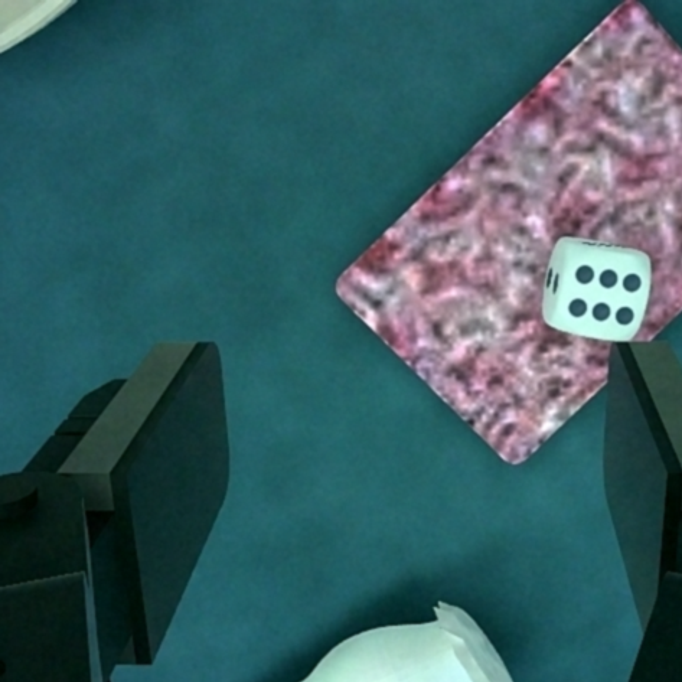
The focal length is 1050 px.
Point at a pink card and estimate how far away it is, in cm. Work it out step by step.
Position in the image: (456, 261)
Edges: (480, 140), (663, 328)
Apparent size = sqrt((663 - 480)^2 + (328 - 140)^2) = 262 px
True size: about 5.5 cm
Distance from the camera = focal length * true size / apparent size = 1050 * 5.5 / 262 = 22.0 cm
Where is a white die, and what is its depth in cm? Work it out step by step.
Position in the image: (584, 271)
Edges: (588, 337), (605, 242)
Apparent size = sqrt((605 - 588)^2 + (337 - 242)^2) = 97 px
True size: about 1.9 cm
Distance from the camera = focal length * true size / apparent size = 1050 * 1.9 / 97 = 20.6 cm
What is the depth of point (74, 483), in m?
0.095
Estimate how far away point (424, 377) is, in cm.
22.0
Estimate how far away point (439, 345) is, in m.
0.219
